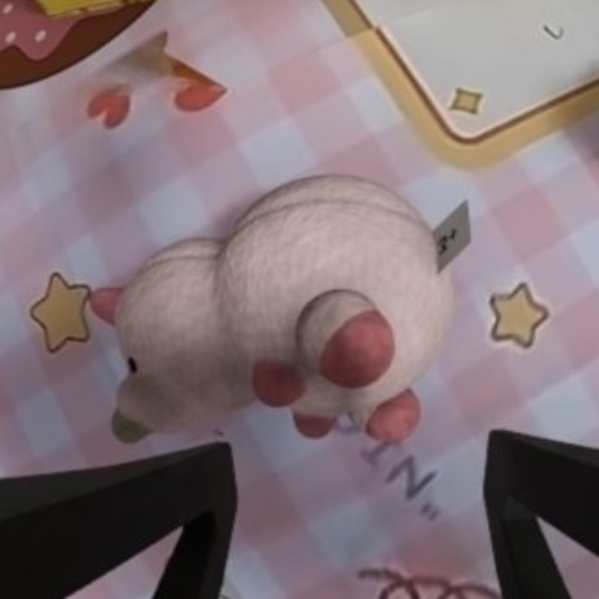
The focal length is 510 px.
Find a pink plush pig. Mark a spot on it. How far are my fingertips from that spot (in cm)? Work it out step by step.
Where the fingertips would meet: at (358, 470), depth ≈ 9.2 cm
Pink plush pig: at (346, 308), depth ≈ 12.2 cm
Ahead = object depth − fingertip depth = 12.2 − 9.2 = 3.0 cm
Right of the fingertips ≈ -0.4 cm
Down from the fingertips ≈ -2.9 cm
Straight-line distance = √(ahead² + right² + down²) = √(3.0² + (-0.4)² + (-2.9)²) = 4.2 cm
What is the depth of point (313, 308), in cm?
12.4
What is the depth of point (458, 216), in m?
0.142
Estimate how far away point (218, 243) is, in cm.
15.9
